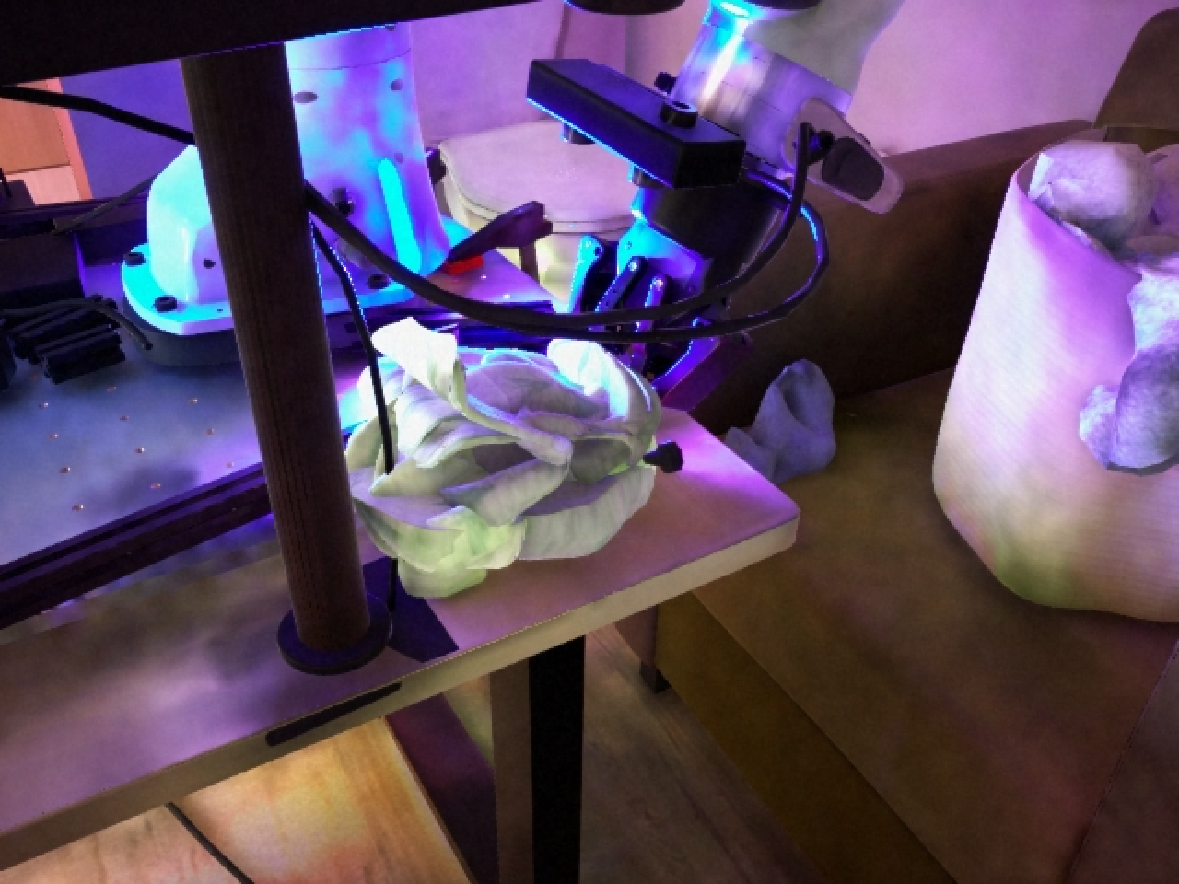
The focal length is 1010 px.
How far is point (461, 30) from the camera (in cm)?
201.4
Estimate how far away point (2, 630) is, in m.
0.469
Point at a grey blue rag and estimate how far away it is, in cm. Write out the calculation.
Location: (787, 431)
Opposite edges: (762, 398), (830, 460)
Size in pixels = √((830 − 762)² + (460 − 398)²) = 92 px
True size ≈ 10.1 cm
Distance = focal length × true size ÷ size in pixels = 1010 × 10.1 ÷ 92 = 110.9 cm
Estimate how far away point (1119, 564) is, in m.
0.834
